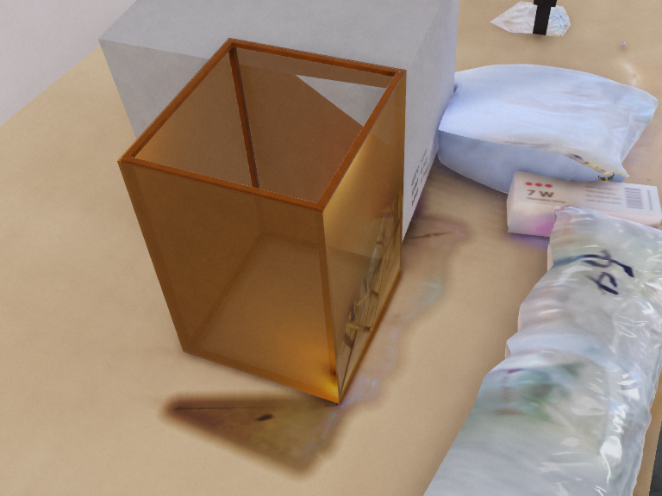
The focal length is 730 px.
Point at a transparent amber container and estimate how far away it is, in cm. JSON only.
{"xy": [237, 253], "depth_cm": 46.3}
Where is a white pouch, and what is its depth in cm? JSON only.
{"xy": [540, 124], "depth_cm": 65.6}
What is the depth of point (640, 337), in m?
0.516
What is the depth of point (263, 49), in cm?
52.0
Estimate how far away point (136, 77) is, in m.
0.615
